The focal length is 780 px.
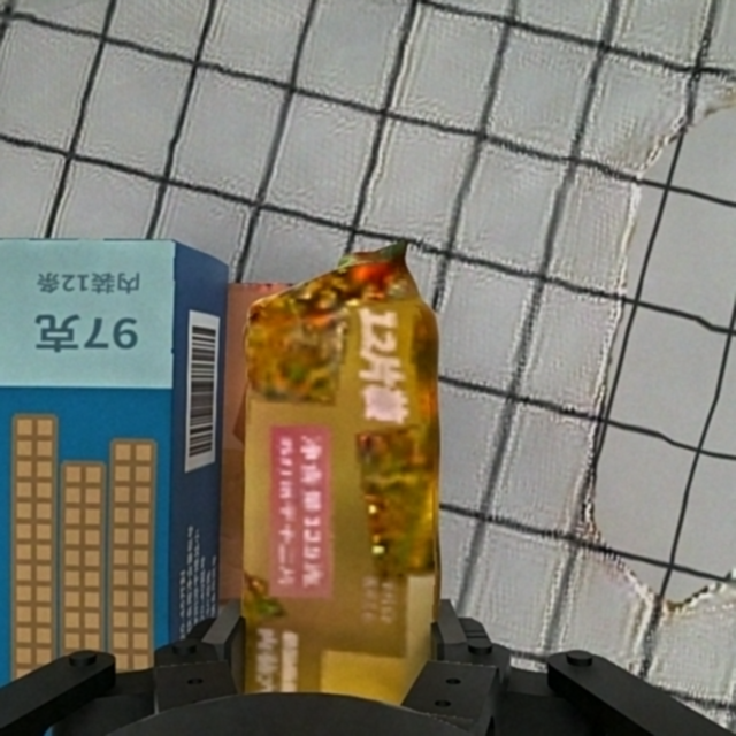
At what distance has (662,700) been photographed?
130mm

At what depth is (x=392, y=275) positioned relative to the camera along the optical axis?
0.181m

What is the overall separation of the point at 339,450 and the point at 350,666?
4.8 cm

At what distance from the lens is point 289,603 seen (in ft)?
0.580

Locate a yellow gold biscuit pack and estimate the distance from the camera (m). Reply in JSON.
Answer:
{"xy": [346, 626], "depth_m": 0.175}

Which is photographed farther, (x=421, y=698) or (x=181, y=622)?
(x=181, y=622)

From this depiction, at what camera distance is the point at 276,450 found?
0.178 metres

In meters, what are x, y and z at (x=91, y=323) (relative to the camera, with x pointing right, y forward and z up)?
(-0.072, 0.204, 0.012)

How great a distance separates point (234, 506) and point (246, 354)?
85 millimetres

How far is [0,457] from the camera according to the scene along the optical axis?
206 millimetres

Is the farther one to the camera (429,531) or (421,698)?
(429,531)

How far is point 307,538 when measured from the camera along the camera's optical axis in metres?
0.177

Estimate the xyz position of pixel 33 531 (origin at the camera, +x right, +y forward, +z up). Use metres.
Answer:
(-0.088, 0.205, -0.043)

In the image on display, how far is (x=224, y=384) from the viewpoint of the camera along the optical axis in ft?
0.830

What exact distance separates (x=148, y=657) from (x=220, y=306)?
4.08 inches

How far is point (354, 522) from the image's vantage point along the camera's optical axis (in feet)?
0.580

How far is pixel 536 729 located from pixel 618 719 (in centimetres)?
2.3

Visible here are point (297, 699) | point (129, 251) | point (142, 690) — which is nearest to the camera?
point (297, 699)
